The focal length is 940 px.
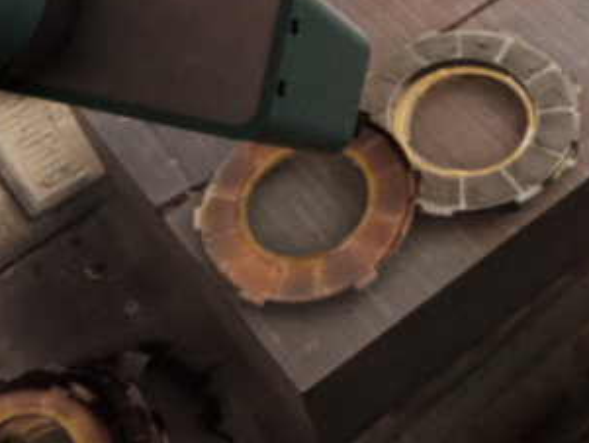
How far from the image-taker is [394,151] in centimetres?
42.7

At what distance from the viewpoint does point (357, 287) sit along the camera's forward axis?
0.400m

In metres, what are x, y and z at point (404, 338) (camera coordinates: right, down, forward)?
(0.049, 0.052, 0.418)

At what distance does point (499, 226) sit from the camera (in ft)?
1.362

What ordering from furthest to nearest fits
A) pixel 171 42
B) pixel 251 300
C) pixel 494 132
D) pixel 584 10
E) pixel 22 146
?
pixel 22 146, pixel 584 10, pixel 494 132, pixel 251 300, pixel 171 42

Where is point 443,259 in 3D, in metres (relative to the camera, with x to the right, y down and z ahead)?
(0.065, 0.017, 0.411)

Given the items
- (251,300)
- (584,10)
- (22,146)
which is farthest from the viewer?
(22,146)

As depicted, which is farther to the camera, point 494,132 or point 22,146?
point 22,146

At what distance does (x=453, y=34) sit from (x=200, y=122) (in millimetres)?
253

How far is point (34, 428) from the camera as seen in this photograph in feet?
1.614

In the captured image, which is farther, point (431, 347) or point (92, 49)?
point (431, 347)

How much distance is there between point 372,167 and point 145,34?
0.193 meters

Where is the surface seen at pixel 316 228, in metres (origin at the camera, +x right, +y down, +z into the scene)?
(0.010, 0.003, 0.431)

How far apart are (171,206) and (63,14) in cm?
20.5

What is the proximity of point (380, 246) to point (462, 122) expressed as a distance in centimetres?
8.4

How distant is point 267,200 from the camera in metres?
0.444

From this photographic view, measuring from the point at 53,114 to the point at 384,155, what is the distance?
0.269 metres

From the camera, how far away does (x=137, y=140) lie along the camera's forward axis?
0.475m

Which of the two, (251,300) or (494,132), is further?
(494,132)

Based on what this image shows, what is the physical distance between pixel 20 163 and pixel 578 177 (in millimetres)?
344

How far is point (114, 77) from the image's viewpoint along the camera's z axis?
253 millimetres

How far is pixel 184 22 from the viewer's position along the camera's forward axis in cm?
24.6

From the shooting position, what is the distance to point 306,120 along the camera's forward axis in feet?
0.858
